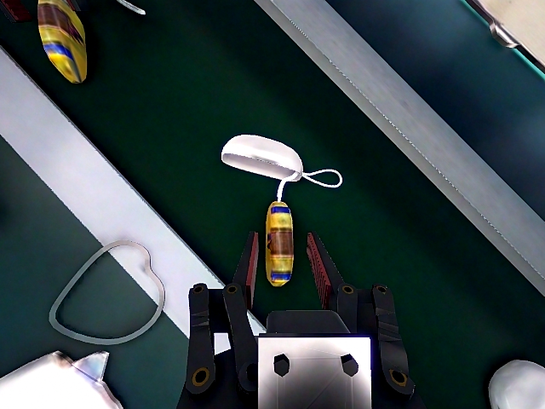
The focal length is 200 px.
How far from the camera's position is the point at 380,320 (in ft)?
0.315

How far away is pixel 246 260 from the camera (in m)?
0.149

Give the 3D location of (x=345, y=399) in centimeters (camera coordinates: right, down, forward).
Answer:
(1.7, 4.6, 4.8)

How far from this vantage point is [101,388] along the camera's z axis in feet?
0.492

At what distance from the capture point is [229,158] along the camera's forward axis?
0.235 m

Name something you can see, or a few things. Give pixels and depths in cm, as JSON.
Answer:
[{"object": "grey rubber band", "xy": [63, 331], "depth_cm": 15.5}, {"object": "white casing", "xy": [278, 156], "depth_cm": 21.9}]

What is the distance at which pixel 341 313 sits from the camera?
10.0 cm

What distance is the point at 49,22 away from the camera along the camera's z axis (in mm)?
193

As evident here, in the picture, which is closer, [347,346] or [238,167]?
[347,346]

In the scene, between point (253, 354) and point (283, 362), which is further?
point (253, 354)

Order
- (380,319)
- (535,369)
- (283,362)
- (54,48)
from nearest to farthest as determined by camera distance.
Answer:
(283,362) → (380,319) → (54,48) → (535,369)

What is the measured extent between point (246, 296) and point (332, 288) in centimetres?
5.5

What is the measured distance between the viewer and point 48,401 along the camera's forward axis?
0.465ft

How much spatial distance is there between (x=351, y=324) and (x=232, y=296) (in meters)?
0.062

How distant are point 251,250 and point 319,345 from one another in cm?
11.6

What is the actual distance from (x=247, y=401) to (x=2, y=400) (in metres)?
0.199

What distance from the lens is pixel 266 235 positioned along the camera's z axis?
0.735 feet

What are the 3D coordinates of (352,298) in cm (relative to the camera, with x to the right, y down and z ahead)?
(4.4, 5.1, 10.9)
